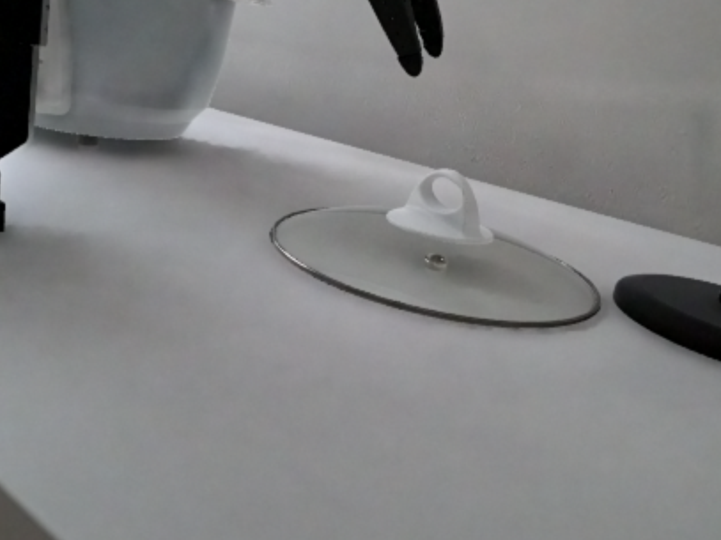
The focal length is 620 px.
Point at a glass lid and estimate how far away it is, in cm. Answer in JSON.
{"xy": [424, 246], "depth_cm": 33.0}
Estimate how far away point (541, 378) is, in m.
0.242
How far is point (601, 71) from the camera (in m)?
0.676
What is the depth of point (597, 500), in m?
0.173
